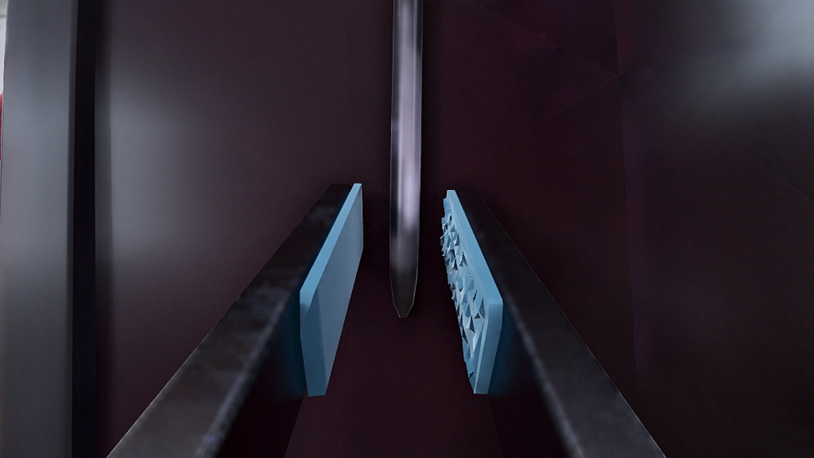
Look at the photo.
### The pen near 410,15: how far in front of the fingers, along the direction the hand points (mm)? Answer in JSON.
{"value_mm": 24}

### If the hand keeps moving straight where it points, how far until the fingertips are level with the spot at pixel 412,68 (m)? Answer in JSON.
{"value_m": 0.017}

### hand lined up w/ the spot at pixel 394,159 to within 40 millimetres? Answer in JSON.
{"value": true}

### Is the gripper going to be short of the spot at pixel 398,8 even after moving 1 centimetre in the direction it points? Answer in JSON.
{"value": true}

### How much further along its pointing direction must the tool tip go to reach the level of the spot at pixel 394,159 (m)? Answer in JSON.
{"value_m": 0.006}

